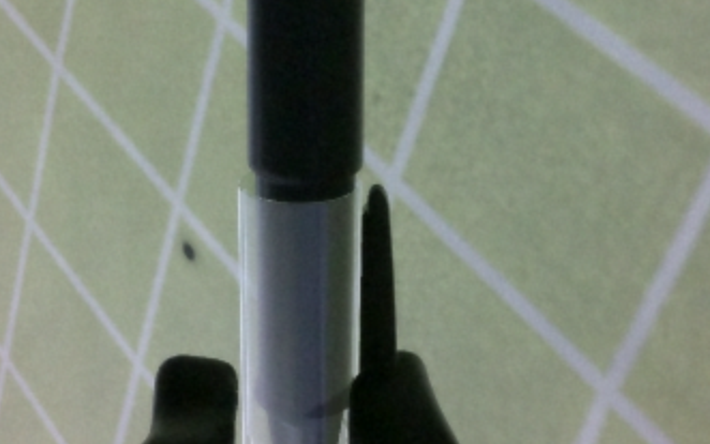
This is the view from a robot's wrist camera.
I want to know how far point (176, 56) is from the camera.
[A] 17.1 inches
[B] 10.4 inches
B
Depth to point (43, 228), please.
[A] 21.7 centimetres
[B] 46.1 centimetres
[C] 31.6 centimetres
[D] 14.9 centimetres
C
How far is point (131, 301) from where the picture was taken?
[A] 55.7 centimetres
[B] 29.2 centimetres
B
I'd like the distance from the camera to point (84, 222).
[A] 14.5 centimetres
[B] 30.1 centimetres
B
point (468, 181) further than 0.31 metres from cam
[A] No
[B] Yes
A
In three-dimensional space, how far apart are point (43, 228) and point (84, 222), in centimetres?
1.9 centimetres
